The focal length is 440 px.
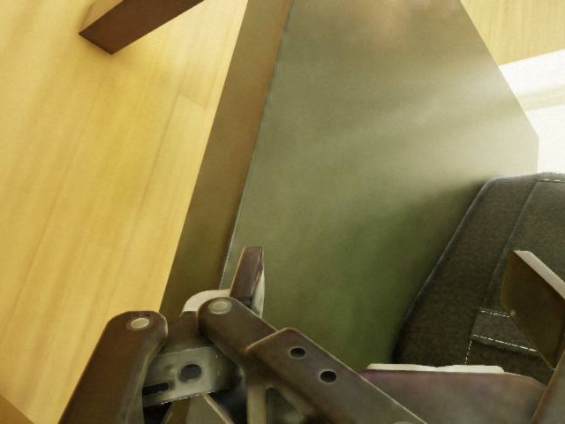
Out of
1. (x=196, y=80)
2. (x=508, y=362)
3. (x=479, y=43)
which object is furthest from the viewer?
(x=196, y=80)

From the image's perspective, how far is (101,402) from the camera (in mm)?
81

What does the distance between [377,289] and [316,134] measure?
12.7 cm

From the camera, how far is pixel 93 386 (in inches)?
3.35

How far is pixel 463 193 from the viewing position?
455 mm

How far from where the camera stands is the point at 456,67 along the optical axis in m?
0.453

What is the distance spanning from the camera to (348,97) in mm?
309

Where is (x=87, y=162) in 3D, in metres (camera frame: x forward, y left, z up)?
(0.620, 0.269, 0.068)

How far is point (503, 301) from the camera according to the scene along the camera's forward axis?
6.04 inches

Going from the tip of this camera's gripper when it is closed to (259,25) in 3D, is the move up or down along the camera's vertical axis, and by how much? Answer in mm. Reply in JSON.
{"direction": "up", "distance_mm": 139}

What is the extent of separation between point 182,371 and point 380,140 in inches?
10.60

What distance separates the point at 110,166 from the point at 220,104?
1.352 feet

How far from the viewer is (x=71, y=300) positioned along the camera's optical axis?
1.960 ft

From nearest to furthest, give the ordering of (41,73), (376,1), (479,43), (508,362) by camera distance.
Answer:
(508,362) → (376,1) → (479,43) → (41,73)

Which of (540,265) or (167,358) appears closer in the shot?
(167,358)

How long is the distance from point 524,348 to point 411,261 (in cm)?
10.6

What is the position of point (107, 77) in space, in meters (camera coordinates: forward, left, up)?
(0.644, 0.252, 0.194)

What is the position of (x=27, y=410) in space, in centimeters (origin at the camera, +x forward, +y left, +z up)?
(55.7, 31.4, -24.5)

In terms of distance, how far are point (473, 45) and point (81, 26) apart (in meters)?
0.514

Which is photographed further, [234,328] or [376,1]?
[376,1]

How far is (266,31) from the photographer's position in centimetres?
27.9

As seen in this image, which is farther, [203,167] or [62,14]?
[62,14]

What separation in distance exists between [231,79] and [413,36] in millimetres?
191

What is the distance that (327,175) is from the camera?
289 mm

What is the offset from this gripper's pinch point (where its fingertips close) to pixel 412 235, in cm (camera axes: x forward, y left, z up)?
(20.3, -7.5, -0.3)

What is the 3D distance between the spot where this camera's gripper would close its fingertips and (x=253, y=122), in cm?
12.1

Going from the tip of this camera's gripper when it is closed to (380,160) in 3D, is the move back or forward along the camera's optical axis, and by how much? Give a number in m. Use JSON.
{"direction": "forward", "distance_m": 0.169}
